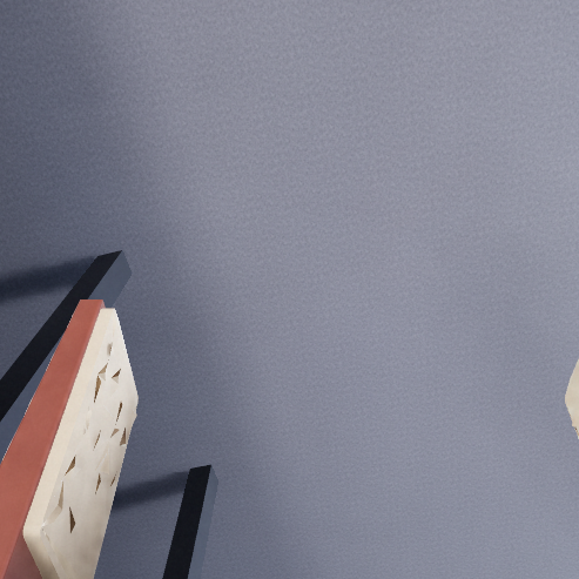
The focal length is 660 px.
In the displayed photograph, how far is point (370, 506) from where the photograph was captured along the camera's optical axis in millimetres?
1198

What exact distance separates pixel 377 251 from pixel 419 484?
1.505ft

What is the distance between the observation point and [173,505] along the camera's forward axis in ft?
3.970

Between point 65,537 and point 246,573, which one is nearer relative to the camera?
point 65,537

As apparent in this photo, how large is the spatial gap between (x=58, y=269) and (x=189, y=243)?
20.9 centimetres

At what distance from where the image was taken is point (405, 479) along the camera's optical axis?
1.170 m

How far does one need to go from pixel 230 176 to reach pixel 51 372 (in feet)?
2.873

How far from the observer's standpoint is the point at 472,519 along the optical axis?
47.43 inches

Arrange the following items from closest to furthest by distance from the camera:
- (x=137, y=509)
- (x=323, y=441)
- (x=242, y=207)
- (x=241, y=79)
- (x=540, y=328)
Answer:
(x=241, y=79), (x=242, y=207), (x=540, y=328), (x=323, y=441), (x=137, y=509)

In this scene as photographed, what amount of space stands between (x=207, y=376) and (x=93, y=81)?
48.0 centimetres

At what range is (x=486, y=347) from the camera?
105.2cm

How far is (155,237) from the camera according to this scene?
99.2 cm

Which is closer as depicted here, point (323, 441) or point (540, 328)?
point (540, 328)

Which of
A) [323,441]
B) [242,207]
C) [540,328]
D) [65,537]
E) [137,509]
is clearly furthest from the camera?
[137,509]

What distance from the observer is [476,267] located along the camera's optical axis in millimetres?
995

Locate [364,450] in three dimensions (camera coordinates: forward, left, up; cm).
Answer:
(114.5, -13.2, -28.2)

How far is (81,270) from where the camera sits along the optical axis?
1.019 meters

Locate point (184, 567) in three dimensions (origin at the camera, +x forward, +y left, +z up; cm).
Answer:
(96.0, 15.3, -40.8)

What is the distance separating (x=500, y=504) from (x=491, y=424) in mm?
183

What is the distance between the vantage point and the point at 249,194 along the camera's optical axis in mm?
960

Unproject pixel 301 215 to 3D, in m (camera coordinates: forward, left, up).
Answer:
(0.970, -0.018, 0.108)

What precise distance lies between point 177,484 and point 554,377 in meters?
0.682
